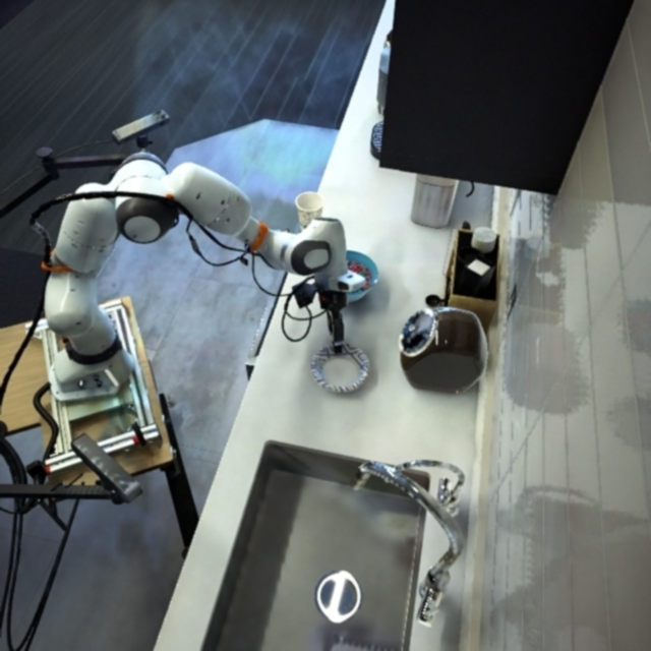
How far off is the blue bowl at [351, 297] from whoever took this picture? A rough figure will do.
1.7 m
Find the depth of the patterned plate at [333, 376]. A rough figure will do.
1.6 m
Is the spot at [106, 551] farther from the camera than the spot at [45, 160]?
yes
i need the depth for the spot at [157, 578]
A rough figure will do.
2.1 m
